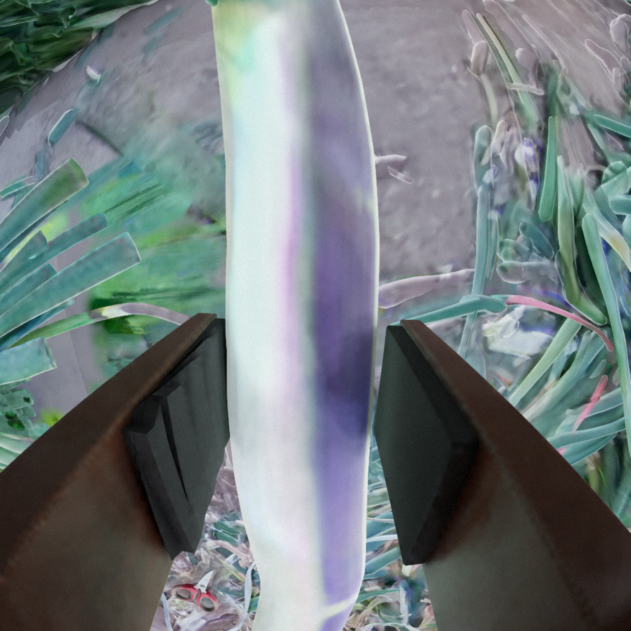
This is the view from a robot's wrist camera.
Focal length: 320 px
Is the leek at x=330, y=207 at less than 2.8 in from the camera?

yes

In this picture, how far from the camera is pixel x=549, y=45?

approx. 11.9 in

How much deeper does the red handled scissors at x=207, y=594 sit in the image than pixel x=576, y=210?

approx. 3.2 in

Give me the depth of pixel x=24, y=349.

approx. 6.9 in

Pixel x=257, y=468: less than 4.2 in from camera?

yes

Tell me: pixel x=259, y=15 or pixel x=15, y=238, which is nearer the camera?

pixel x=259, y=15

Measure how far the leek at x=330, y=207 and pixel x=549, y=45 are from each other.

approx. 26.1 in

